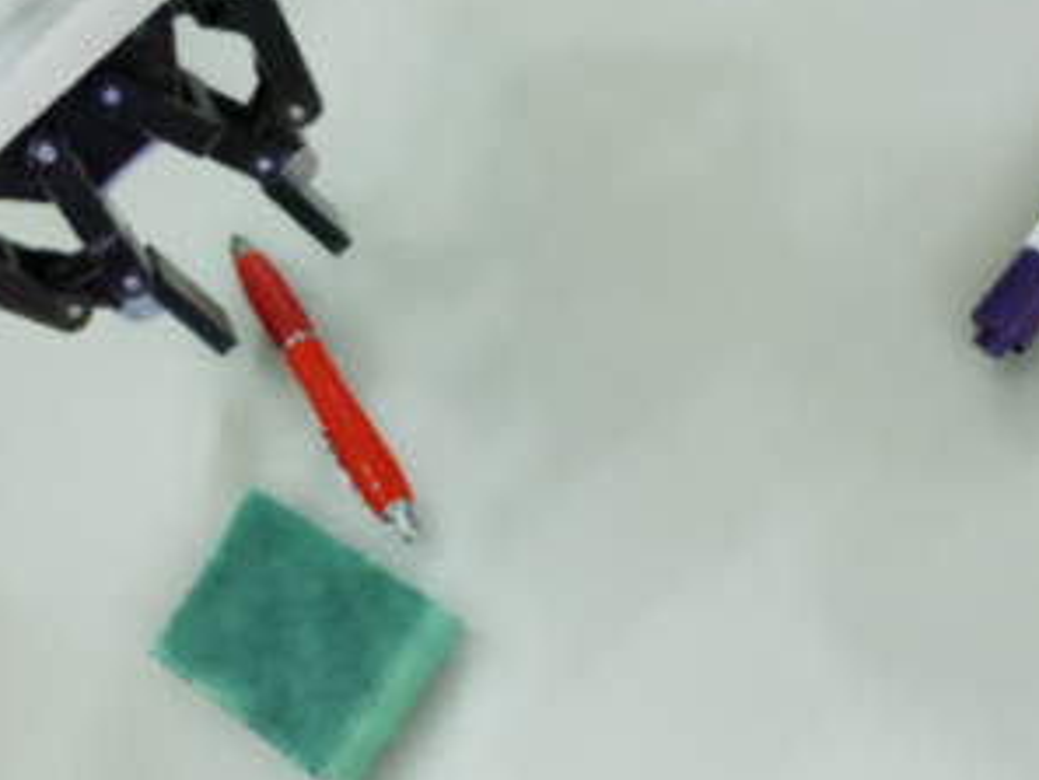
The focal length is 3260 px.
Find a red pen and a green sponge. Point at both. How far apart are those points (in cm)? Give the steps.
Red pen: at (376, 463), depth ≈ 96.8 cm
Green sponge: at (330, 624), depth ≈ 94.7 cm
Difference across the image ≈ 4.9 cm
Depth difference = 96.8 - 94.7 = 2.1 cm
Straight-line distance = √(difference across the image² + depth difference²) = √(4.9² + 2.1²) = 5.3 cm
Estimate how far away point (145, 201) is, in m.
1.079
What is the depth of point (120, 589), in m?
1.022
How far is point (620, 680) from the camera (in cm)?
90.7
